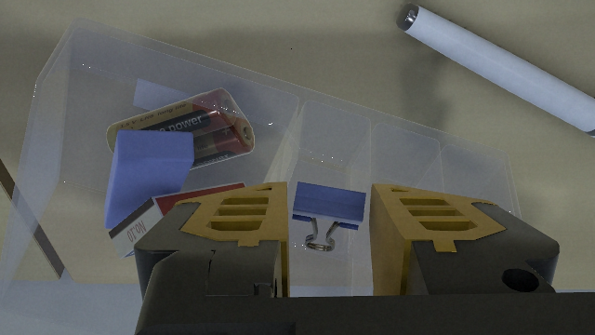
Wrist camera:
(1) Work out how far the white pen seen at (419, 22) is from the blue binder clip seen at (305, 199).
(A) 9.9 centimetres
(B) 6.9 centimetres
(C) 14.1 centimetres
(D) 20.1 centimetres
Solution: (B)
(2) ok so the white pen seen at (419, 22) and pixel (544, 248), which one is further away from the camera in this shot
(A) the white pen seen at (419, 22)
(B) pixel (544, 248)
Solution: (A)
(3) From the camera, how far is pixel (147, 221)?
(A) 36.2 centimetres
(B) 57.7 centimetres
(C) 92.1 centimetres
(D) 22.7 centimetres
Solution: (D)
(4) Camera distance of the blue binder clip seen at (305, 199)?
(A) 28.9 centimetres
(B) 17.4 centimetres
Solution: (B)
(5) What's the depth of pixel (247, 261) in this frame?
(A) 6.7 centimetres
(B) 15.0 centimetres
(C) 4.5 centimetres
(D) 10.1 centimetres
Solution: (D)
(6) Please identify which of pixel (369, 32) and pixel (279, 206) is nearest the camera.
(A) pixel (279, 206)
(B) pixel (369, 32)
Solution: (A)
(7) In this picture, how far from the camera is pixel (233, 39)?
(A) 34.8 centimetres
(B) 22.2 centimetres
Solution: (B)
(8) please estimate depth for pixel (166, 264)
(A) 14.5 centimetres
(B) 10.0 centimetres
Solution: (B)
